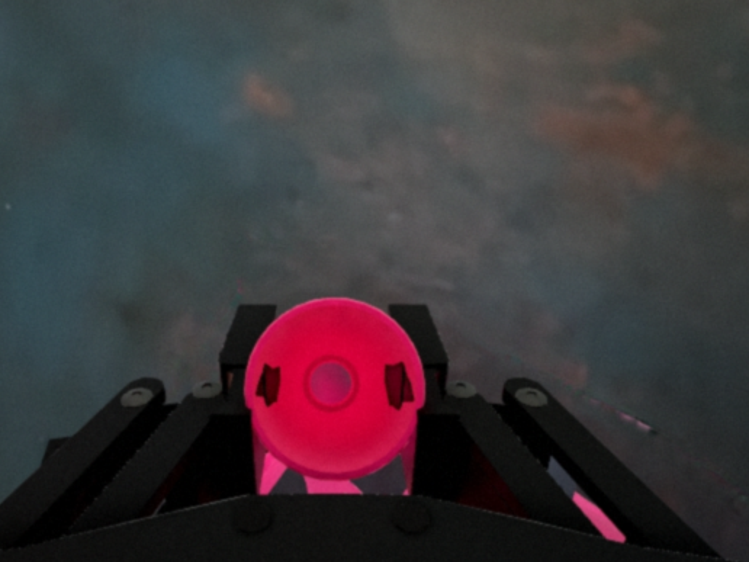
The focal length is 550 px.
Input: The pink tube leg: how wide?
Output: The estimated width of the pink tube leg is 2.6 cm.
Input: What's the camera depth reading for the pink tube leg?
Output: The pink tube leg sits 11.4 cm from the camera.
